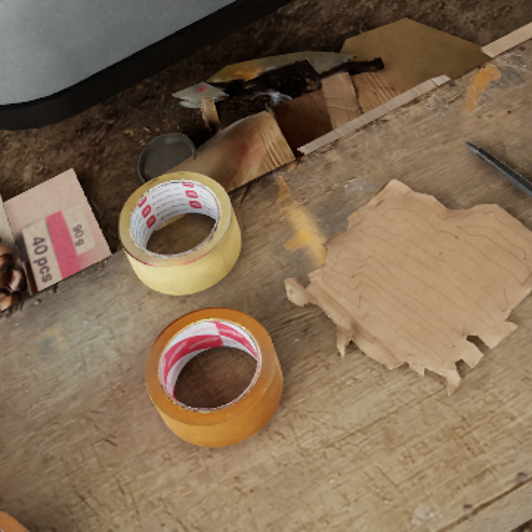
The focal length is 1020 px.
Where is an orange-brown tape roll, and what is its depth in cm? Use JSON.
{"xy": [265, 399], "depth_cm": 77.7}
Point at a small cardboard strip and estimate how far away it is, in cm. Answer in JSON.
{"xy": [340, 110], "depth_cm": 132.1}
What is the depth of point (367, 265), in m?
0.862
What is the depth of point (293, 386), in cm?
81.7
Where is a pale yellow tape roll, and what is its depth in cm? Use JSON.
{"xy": [212, 201], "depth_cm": 89.0}
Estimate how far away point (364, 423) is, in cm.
79.0
